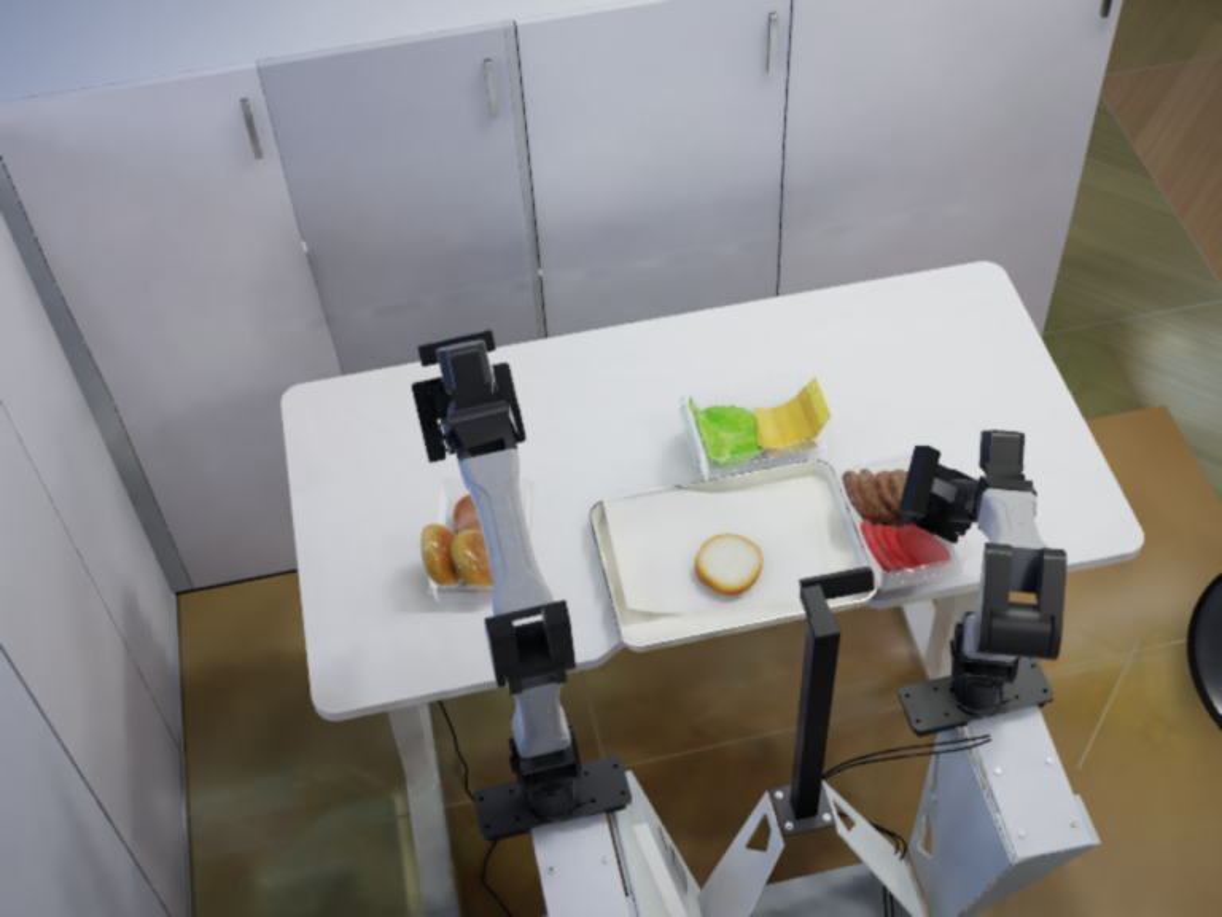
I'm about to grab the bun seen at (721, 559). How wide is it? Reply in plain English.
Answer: The estimated width of the bun seen at (721, 559) is 0.09 meters.
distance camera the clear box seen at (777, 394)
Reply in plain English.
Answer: From the viewpoint of this photo, the clear box seen at (777, 394) is 2.45 meters away.
